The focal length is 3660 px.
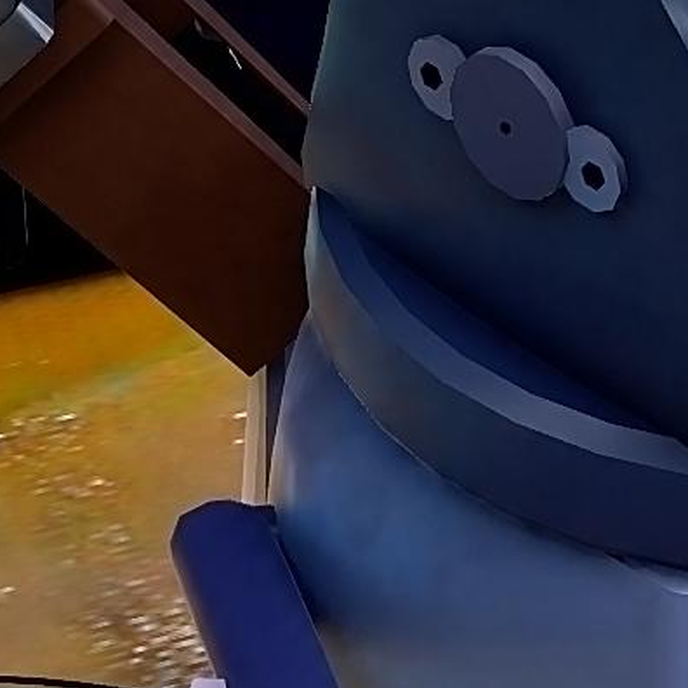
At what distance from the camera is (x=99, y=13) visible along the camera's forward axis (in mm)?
468

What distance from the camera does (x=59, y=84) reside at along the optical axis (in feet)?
1.61

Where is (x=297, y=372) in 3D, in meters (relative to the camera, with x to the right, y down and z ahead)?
(-0.006, 0.003, 0.446)

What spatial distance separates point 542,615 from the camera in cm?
40.7

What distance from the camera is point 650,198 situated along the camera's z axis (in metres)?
0.38

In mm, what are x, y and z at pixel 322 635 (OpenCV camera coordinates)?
(-3, 35, 437)

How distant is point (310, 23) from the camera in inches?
58.69

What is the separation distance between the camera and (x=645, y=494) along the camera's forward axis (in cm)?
39.2

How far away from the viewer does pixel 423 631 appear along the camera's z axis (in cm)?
41.9

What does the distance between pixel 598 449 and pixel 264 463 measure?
6.07 inches

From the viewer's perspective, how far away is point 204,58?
524 mm

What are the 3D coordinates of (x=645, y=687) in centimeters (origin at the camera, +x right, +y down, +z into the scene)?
(3.3, 3.8, 40.0)

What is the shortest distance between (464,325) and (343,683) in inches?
2.11

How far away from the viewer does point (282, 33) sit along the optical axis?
1488mm

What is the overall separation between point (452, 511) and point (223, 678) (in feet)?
0.11
